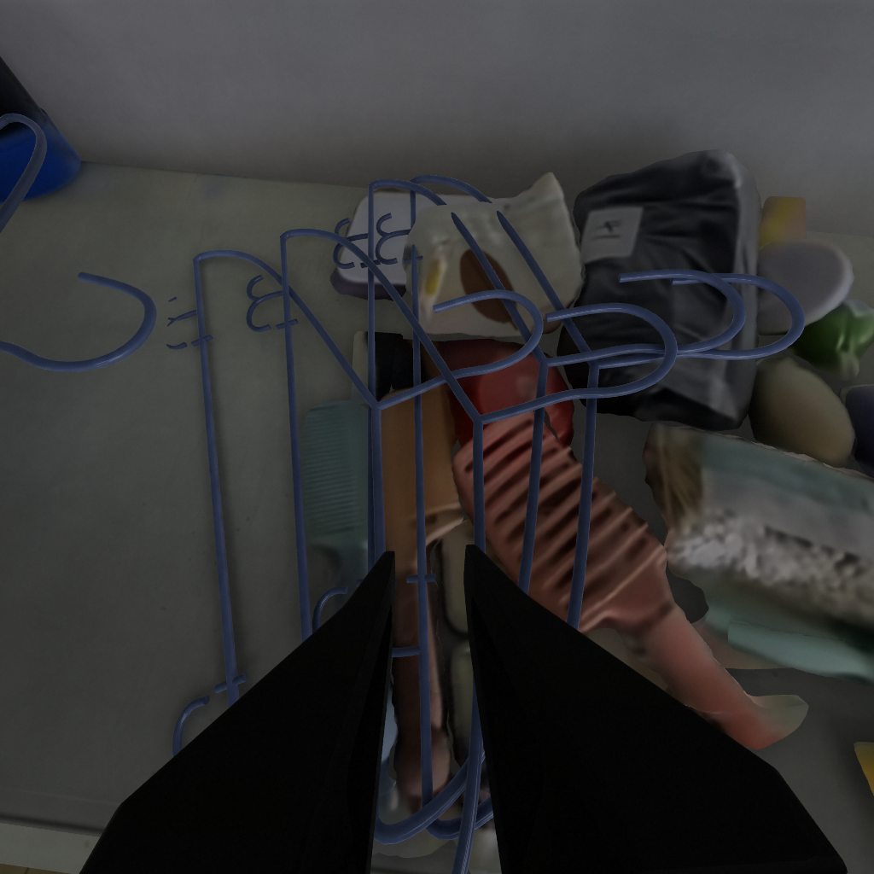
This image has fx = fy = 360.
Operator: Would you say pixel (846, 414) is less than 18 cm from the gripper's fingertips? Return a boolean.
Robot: false
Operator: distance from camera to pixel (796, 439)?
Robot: 22.2 cm
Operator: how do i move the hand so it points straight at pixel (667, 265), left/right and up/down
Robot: right: 17.3 cm / up: 9.2 cm
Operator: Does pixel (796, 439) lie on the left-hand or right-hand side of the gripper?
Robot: right
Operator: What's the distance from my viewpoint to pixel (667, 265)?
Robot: 25.0 cm
